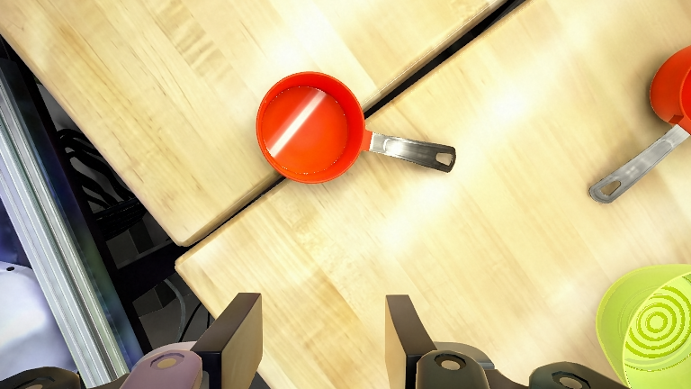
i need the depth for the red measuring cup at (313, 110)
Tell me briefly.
That's 25.7 centimetres.

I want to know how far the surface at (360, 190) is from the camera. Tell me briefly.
Looks like 27.3 centimetres.

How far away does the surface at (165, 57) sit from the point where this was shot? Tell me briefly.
I'd estimate 26.3 centimetres.

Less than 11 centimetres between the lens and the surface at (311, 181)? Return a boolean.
false

